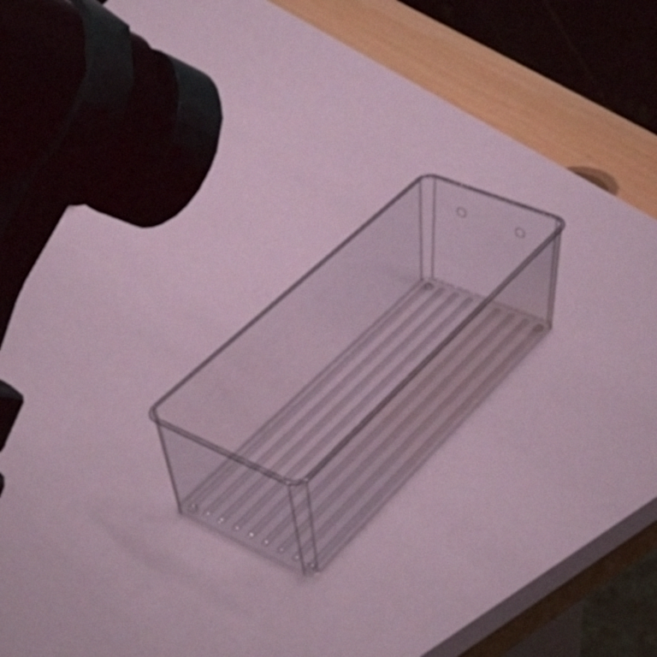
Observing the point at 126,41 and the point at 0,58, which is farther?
the point at 126,41

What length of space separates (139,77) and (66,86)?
0.98 inches

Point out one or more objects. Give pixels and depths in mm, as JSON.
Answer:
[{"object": "clear plastic tray", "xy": [409, 317], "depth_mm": 977}]

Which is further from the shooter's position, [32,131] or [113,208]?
[113,208]

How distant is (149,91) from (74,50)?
0.085ft

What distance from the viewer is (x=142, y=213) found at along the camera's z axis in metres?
0.48

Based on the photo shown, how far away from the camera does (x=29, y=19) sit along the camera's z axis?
1.413 feet

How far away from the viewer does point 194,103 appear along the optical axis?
47.0 centimetres

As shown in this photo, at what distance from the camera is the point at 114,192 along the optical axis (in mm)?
476

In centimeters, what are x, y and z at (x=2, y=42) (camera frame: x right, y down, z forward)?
(-8.4, -7.4, 42.4)

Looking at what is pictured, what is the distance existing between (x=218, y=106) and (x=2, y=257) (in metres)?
0.08

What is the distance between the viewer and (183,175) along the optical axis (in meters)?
0.47

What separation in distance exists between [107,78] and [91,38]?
0.01 m

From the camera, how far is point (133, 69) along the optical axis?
17.72 inches

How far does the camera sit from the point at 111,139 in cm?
44.7

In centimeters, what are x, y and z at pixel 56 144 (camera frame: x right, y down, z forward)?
(-7.3, -5.0, 44.1)

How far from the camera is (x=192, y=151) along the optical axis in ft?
1.54
